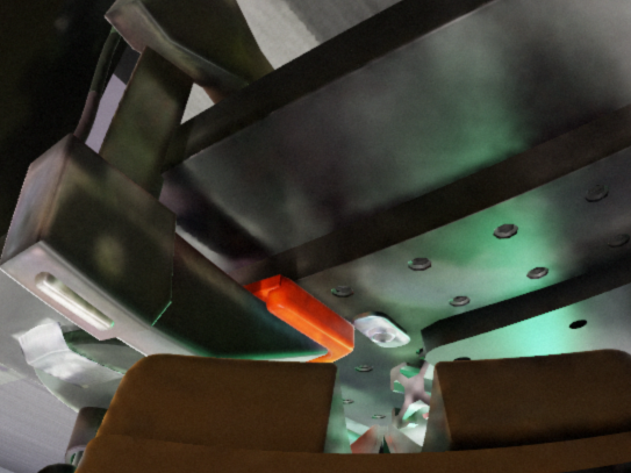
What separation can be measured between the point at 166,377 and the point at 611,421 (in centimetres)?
3.8

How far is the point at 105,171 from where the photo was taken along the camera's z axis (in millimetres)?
123

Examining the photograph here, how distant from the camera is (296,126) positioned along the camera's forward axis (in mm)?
135

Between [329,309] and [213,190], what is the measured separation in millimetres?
50

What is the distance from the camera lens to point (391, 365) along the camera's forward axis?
213mm

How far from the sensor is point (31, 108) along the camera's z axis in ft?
2.487

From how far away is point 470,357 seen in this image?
186 millimetres

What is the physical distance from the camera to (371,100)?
0.418 ft

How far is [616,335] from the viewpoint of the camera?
6.98 inches

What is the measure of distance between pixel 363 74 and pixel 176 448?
0.096 metres

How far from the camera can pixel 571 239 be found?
0.487ft

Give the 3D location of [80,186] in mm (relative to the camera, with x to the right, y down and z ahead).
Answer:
(-50, -9, 117)

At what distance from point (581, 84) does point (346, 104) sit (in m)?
0.054

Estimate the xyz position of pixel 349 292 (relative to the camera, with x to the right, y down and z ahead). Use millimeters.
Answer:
(10, 16, 172)

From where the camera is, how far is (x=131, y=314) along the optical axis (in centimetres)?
12.0

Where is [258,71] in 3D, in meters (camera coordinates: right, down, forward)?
(-0.019, -0.052, 0.183)
